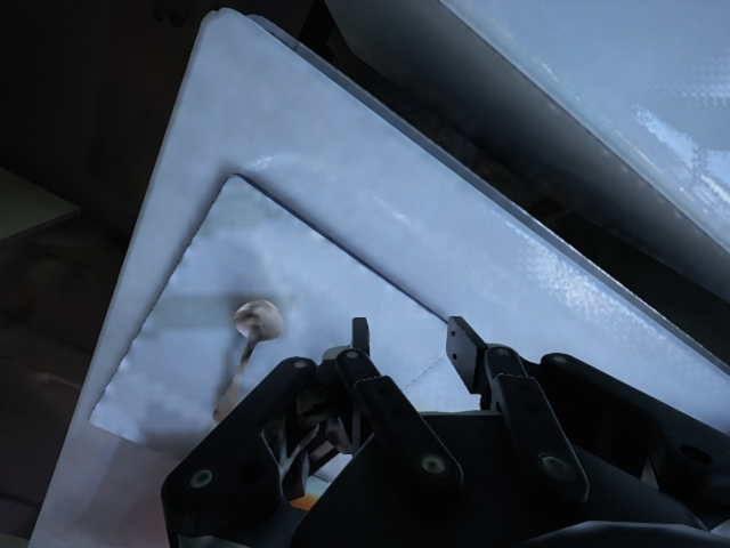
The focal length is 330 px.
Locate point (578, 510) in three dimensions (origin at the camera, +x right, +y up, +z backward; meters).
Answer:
(0.041, -0.046, -0.064)

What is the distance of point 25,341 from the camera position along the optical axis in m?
0.80

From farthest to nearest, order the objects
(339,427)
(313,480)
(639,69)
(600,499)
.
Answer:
(313,480), (339,427), (639,69), (600,499)

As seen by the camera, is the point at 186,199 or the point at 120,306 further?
the point at 120,306

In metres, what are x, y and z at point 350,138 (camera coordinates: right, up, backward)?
(-0.008, 0.077, -0.187)

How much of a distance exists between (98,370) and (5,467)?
2.090 ft

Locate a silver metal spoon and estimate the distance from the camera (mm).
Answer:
(257, 313), 236 mm

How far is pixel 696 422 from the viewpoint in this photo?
8.7 cm

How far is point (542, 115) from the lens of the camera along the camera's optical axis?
0.23m

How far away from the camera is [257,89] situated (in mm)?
176

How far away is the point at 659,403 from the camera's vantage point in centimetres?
9.5

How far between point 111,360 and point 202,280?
12.8cm

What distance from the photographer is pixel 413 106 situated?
0.99m

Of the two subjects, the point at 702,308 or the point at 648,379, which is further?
the point at 702,308

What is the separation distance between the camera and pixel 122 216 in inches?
46.69

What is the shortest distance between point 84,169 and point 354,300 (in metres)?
1.33

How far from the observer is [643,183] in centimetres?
21.9
